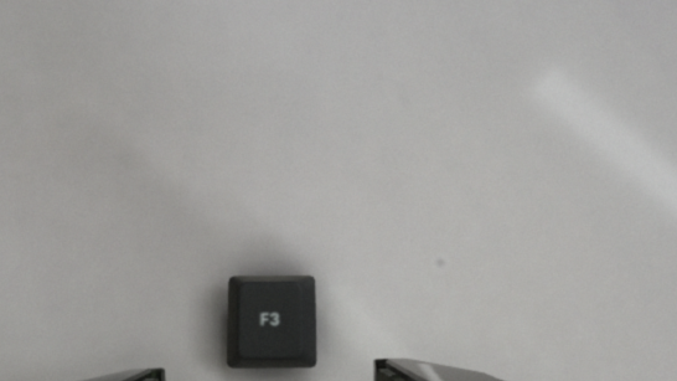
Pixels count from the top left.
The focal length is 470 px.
What's the length of the vector from the surface at <223, 3> to the surface at <389, 118> in metres? Around 0.052 m, point to point.
Judging from the image, how far is the surface at <501, 235> from the surface at <403, 341> in metres? 0.033 m or so.
Determine whether the surface at <501, 235> is positioned at a distance of less than 0.3 m from the camera. True or false? True
How far away from the viewer does the surface at <223, 3> sit in metres? 0.118 m.
